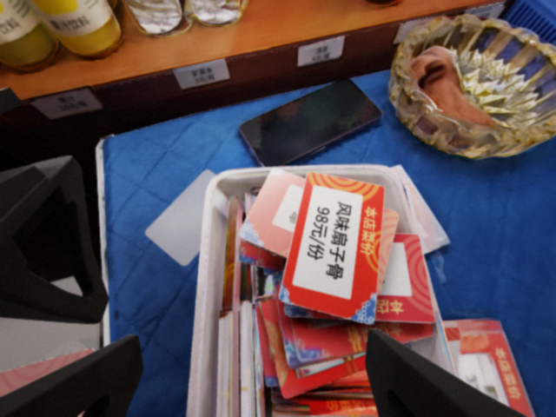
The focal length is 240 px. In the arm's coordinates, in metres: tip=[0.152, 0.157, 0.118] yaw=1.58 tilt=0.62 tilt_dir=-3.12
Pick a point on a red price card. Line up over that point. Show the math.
Red price card: at (340, 243)
Going straight down, the gripper lands at: (266, 327)
Offset right in the picture ≈ 0.046 m
Offset up in the picture ≈ 0.049 m
Picture right, in the arm's axes = (cos(yaw), sin(yaw)) = (cos(1.58), sin(1.58)) = (-0.009, 1.000)
Picture up, in the arm's axes = (-sin(yaw), cos(yaw)) = (-1.000, -0.009)
Move = offset right · picture right + offset up · picture up = 0.046 · (-0.009, 1.000) + 0.049 · (-1.000, -0.009) = (-0.049, 0.046) m
New position = tip + move = (0.152, 0.157) + (-0.049, 0.046) = (0.103, 0.203) m
Length of the move = √((-0.049)² + 0.046²) = 0.067 m
Lined up already (within 0.02 m)? 0.067 ≥ 0.02, so no
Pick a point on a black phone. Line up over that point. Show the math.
Black phone: at (294, 144)
Going straight down, the gripper lands at: (266, 327)
Offset right in the picture ≈ 0.027 m
Offset up in the picture ≈ 0.186 m
Picture right, in the arm's axes = (cos(yaw), sin(yaw)) = (cos(1.58), sin(1.58)) = (-0.009, 1.000)
Picture up, in the arm's axes = (-sin(yaw), cos(yaw)) = (-1.000, -0.009)
Move = offset right · picture right + offset up · picture up = 0.027 · (-0.009, 1.000) + 0.186 · (-1.000, -0.009) = (-0.186, 0.025) m
New position = tip + move = (0.152, 0.157) + (-0.186, 0.025) = (-0.034, 0.182) m
Length of the move = √((-0.186)² + 0.025²) = 0.188 m
Lined up already (within 0.02 m)? 0.188 ≥ 0.02, so no
